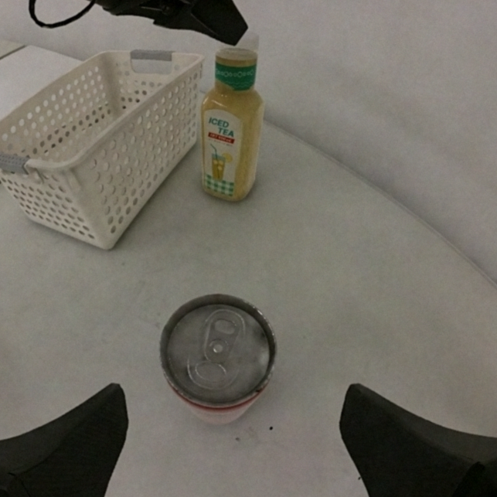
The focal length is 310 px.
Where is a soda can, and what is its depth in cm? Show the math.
Location: (236, 349)
Edges: (175, 310), (260, 395)
Size in pixels = sqrt((260 - 175)^2 + (395 - 310)^2) = 120 px
Real size: about 5.7 cm
Depth = focal length * real size / size in pixels = 310 * 5.7 / 120 = 14.7 cm
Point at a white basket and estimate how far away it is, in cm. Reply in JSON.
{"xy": [101, 179], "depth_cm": 25.7}
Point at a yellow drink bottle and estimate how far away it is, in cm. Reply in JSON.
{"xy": [228, 180], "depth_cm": 35.0}
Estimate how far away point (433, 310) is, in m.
0.322
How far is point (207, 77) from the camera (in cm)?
49.6
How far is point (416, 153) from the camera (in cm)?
33.4
